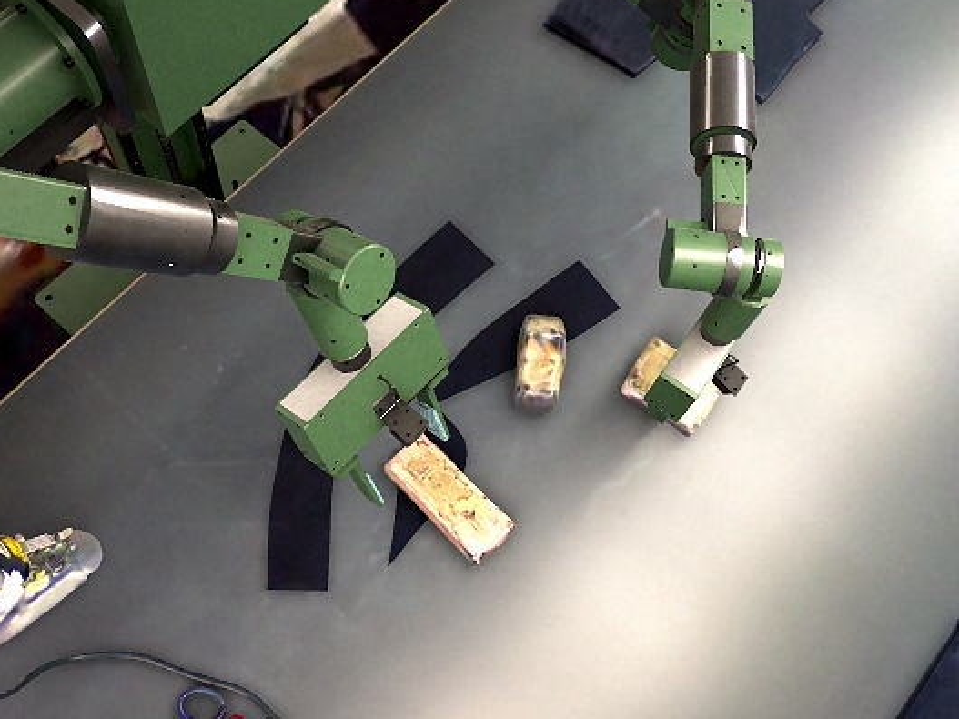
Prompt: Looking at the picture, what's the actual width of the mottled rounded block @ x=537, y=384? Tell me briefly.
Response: Close to 52 millimeters.

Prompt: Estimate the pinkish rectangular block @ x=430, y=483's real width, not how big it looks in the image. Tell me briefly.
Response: Approximately 59 millimeters.

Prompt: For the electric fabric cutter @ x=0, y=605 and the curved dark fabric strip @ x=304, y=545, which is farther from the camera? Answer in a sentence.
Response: The curved dark fabric strip lies farther out.

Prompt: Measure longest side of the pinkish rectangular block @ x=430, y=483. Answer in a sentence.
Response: I'd say 145 millimeters.

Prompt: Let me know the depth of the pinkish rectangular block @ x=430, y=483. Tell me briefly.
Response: 1109 millimeters from the camera.

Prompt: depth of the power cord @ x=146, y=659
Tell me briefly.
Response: Maybe 1060 millimeters.

